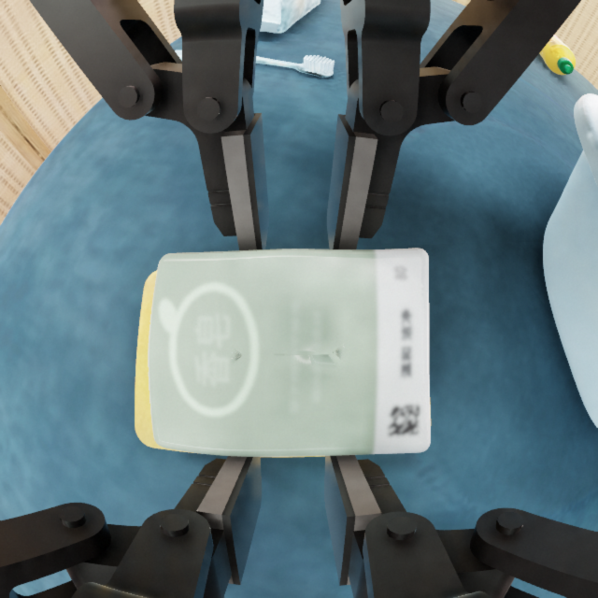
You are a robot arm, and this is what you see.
Looking at the gripper, is the toothbrush at column 315, row 67 off to its left or its right? right
How far is it, along the gripper's heading, from the fingertips to the toothbrush at column 315, row 67? around 9.8 cm
